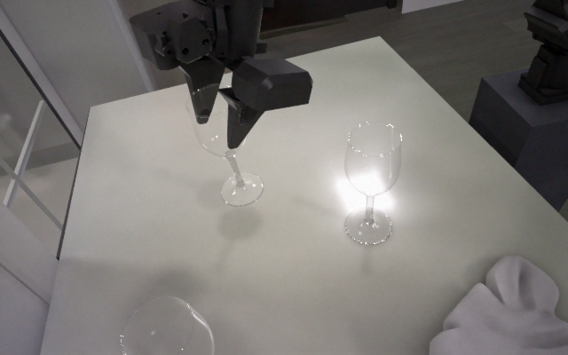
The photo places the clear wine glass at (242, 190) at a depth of 47.6 centimeters.
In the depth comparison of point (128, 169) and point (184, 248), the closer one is point (184, 248).
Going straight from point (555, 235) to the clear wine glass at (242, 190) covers 35.9 centimeters.
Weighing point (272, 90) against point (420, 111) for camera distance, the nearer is point (272, 90).
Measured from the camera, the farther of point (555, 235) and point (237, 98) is point (555, 235).
